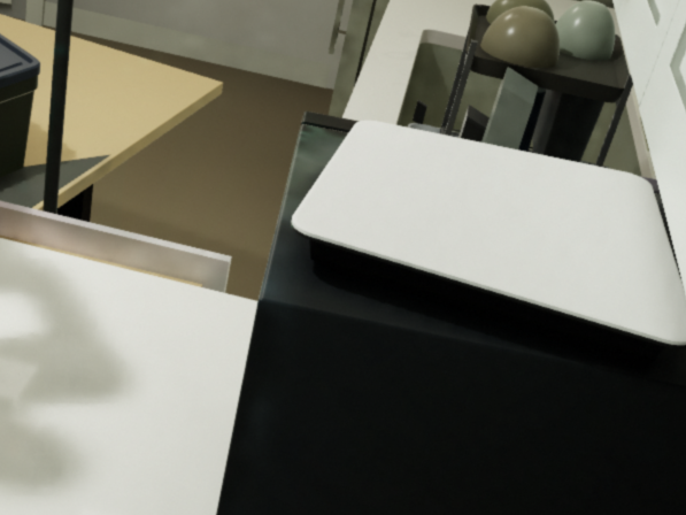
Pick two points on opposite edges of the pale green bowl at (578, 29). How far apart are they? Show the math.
Real size ≈ 8.6 cm
Edges: (584, 0), (584, 58)
Size in pixels = 58 - 0 = 58 px
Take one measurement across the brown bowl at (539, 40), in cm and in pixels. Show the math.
Real size ≈ 10.1 cm
Edges: (489, 27), (559, 44)
Size in pixels = sqrt((559 - 489)^2 + (44 - 27)^2) = 72 px
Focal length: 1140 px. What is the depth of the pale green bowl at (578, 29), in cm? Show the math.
Distance = focal length * real size / size in pixels = 1140 * 8.6 / 58 = 169.0 cm
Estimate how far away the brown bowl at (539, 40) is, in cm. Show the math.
Distance = focal length * real size / size in pixels = 1140 * 10.1 / 72 = 159.9 cm
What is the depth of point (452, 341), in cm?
74.3
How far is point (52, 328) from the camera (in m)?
1.294
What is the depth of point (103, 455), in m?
1.120
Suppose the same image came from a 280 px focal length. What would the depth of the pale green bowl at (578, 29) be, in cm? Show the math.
Distance = focal length * real size / size in pixels = 280 * 8.6 / 58 = 41.5 cm
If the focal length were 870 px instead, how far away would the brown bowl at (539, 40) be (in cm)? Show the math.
Distance = focal length * real size / size in pixels = 870 * 10.1 / 72 = 122.0 cm
